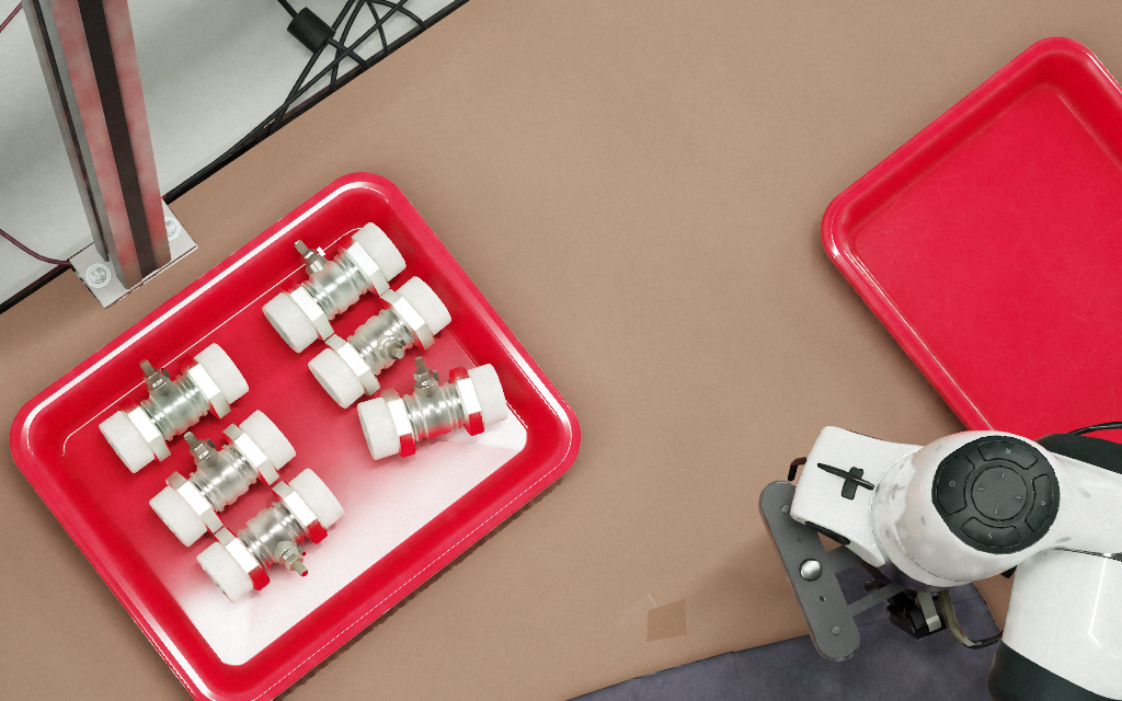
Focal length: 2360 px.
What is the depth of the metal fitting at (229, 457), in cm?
162.0
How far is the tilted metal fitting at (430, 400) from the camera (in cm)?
165.2
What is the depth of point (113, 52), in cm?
120.6
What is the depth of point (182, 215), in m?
1.706
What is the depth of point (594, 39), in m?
1.770
